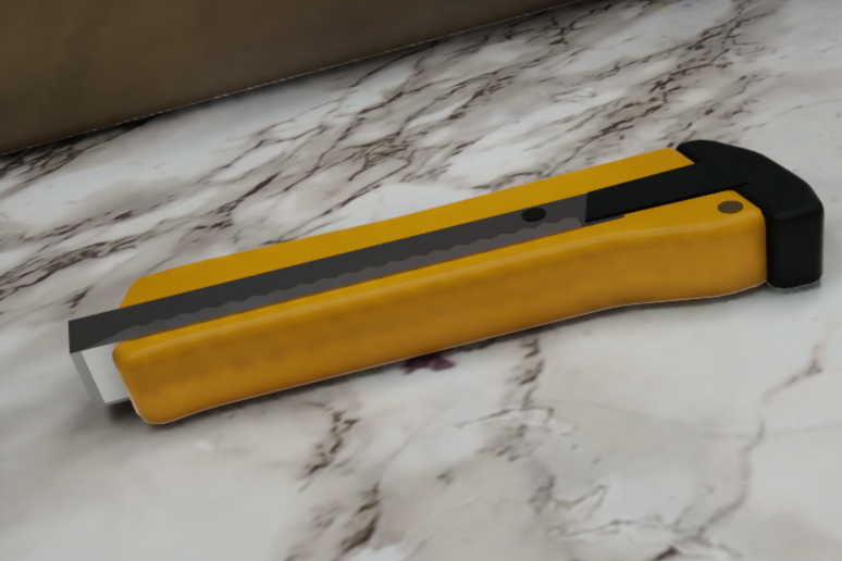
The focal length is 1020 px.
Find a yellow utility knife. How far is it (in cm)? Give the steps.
Pixel: (715, 244)
Edge pixels: (71, 358), (818, 197)
Size in pixels = √((818 - 71)² + (358 - 197)²) = 764 px
Real size ≈ 12.9 cm
Depth = focal length · real size / size in pixels = 1020 · 12.9 / 764 = 17.2 cm
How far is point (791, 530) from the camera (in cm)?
13.8
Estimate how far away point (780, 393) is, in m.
0.16
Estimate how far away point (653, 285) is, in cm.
18.2
